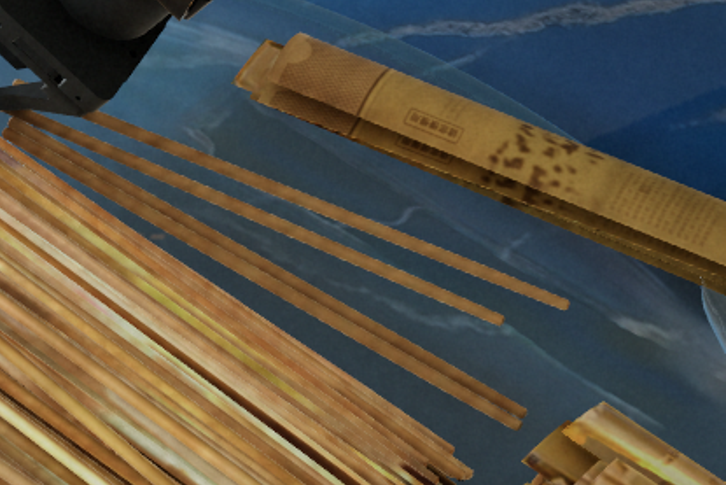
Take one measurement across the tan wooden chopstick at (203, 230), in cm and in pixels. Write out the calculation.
Real size ≈ 27.1 cm
Endpoints: (9, 119), (526, 415)
Size in pixels = √((526 - 9)² + (415 - 119)²) = 596 px
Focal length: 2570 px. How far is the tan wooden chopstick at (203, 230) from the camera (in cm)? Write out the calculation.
Depth = focal length × real size / size in pixels = 2570 × 27.1 / 596 = 116.9 cm
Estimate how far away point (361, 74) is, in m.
1.147
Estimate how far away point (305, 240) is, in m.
1.114
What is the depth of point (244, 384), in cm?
102.4
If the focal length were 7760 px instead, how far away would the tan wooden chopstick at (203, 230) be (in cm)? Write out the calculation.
Depth = focal length × real size / size in pixels = 7760 × 27.1 / 596 = 352.8 cm
